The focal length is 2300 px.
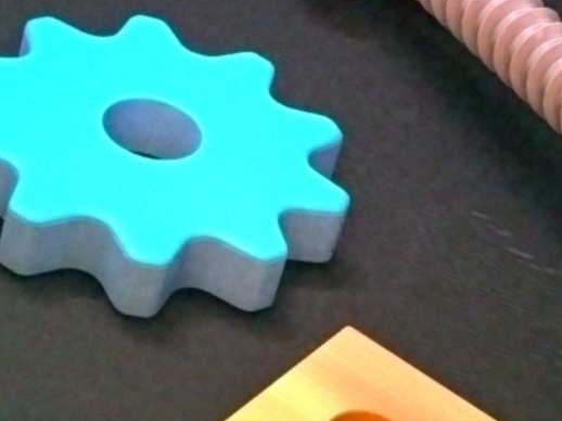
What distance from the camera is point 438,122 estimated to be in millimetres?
334

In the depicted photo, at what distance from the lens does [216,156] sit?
0.30 metres

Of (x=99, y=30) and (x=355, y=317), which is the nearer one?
(x=355, y=317)

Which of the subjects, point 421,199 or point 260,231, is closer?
point 260,231

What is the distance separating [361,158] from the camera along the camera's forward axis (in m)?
0.32

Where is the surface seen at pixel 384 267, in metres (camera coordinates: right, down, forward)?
(0.014, 0.008, 0.304)

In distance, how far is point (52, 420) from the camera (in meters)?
0.27

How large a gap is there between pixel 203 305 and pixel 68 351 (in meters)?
0.02

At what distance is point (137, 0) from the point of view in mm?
341

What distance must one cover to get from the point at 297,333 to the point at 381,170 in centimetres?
4.0

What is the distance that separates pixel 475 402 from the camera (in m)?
0.29

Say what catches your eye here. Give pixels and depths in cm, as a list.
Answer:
- turquoise gear (206, 195): 29.0 cm

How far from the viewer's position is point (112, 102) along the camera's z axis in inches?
11.86

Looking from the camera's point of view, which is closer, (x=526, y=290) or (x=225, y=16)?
(x=526, y=290)

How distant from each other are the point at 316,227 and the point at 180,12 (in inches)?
2.30

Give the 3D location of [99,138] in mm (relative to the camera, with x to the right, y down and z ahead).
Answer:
(-23, -9, 294)

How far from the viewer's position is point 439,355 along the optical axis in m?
0.29
